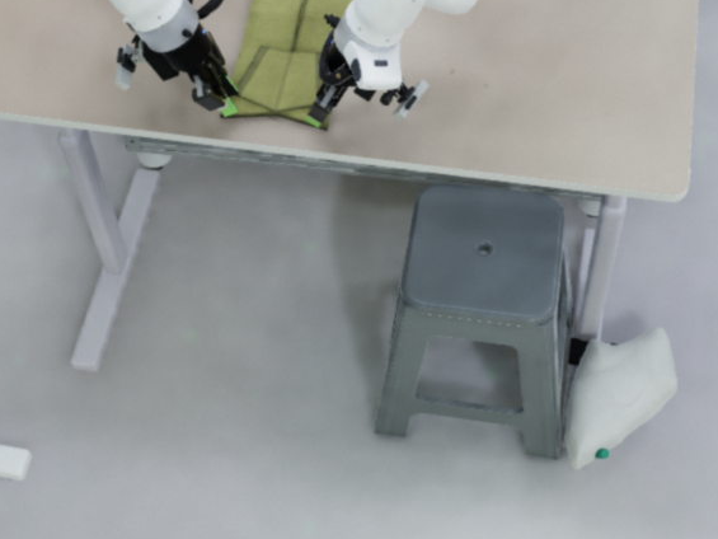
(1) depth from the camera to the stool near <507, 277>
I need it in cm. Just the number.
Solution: 245
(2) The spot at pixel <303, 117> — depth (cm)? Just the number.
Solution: 210
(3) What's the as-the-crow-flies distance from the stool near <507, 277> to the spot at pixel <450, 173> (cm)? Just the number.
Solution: 44
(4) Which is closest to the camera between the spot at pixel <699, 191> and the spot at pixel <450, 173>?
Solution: spot at pixel <450, 173>
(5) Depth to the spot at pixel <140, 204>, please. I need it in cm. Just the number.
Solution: 307
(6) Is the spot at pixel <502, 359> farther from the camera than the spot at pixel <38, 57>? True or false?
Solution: true
